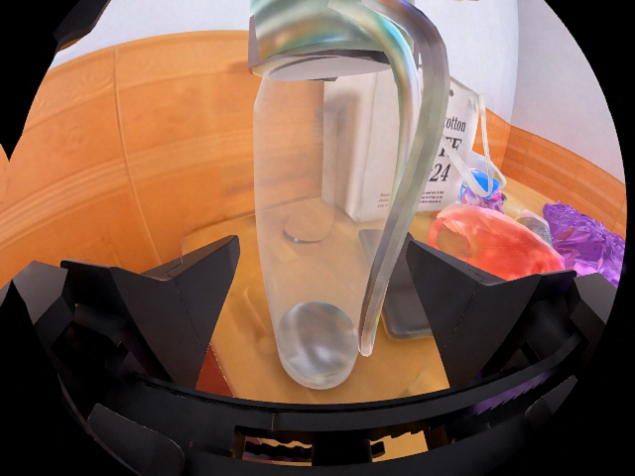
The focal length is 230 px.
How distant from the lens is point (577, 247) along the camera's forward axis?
0.20 meters

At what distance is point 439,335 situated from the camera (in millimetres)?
80

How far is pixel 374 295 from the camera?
0.06 meters

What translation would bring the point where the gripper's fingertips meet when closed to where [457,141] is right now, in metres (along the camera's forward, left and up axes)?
(0.171, -0.207, 0.150)

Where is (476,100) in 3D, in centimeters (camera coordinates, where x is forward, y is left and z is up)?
(25.3, -24.5, 21.1)

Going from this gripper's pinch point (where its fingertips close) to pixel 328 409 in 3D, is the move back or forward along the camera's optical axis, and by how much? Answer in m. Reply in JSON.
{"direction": "back", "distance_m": 0.074}

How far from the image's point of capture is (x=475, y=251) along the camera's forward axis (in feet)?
0.77

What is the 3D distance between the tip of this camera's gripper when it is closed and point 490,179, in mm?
238

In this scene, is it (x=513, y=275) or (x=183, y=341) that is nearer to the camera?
(x=183, y=341)

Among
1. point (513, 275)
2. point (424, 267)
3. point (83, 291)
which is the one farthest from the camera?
point (513, 275)

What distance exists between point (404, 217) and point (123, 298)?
0.07m

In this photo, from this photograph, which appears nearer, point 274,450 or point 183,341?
point 274,450

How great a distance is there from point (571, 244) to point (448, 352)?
1.323ft

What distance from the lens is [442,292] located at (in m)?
0.08

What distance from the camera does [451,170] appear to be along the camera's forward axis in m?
0.32

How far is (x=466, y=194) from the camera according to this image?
29.4 centimetres

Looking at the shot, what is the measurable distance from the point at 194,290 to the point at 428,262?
91 mm

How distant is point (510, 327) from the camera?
0.05 m

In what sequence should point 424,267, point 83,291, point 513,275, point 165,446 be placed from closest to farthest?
point 165,446, point 83,291, point 424,267, point 513,275

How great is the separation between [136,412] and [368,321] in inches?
2.76

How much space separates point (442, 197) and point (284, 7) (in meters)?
0.39

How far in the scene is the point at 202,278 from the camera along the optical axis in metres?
0.07

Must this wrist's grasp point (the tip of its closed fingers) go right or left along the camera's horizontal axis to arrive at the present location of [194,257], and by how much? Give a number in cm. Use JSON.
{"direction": "left", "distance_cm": 4.8}

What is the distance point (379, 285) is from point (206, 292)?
0.199 ft

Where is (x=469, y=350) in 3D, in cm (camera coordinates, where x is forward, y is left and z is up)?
(6.1, -5.2, -3.9)

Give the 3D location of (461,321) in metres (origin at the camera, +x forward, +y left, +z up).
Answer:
(0.067, -0.051, -0.030)

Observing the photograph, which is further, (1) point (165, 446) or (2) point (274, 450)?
(2) point (274, 450)
